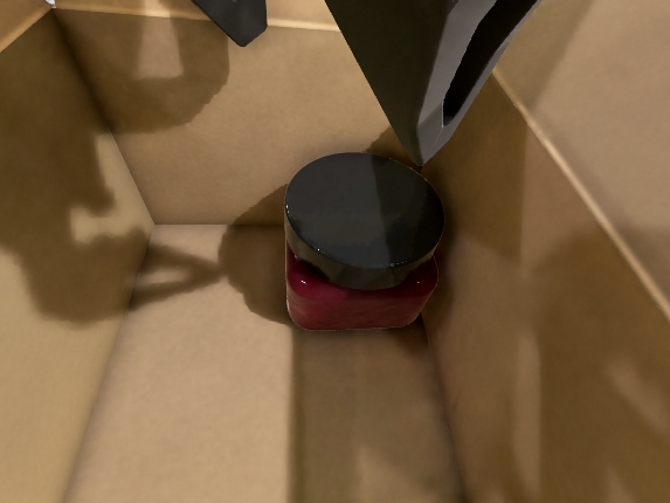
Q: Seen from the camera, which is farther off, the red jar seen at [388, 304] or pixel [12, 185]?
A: the red jar seen at [388, 304]
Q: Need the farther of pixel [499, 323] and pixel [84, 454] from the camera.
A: pixel [84, 454]
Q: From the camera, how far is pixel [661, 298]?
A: about 7.4 centimeters
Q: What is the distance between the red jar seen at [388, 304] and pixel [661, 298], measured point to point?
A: about 11.7 centimeters
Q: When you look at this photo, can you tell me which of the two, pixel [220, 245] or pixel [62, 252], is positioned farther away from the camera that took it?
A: pixel [220, 245]
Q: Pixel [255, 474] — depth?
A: about 15.6 centimeters
